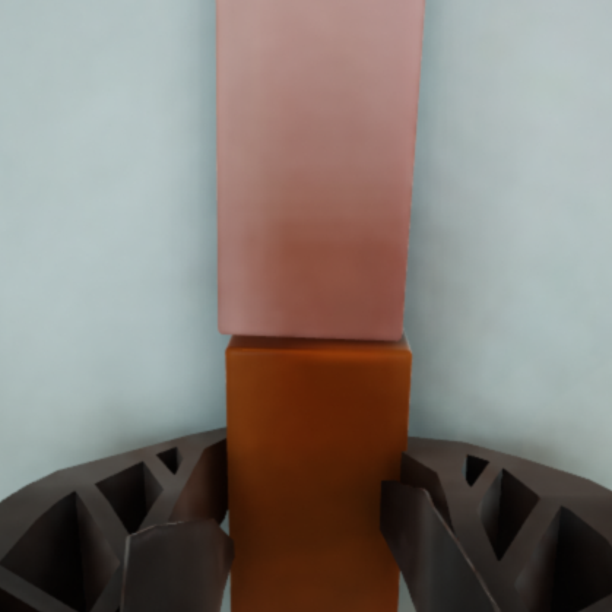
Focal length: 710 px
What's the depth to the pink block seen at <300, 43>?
0.093 m
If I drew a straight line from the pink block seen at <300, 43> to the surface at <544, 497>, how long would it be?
0.065 m
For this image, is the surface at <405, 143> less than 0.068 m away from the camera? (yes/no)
No
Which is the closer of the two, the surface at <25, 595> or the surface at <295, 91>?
The surface at <25, 595>
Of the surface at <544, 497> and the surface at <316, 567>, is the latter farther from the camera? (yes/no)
Yes
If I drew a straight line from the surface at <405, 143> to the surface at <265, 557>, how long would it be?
0.067 m
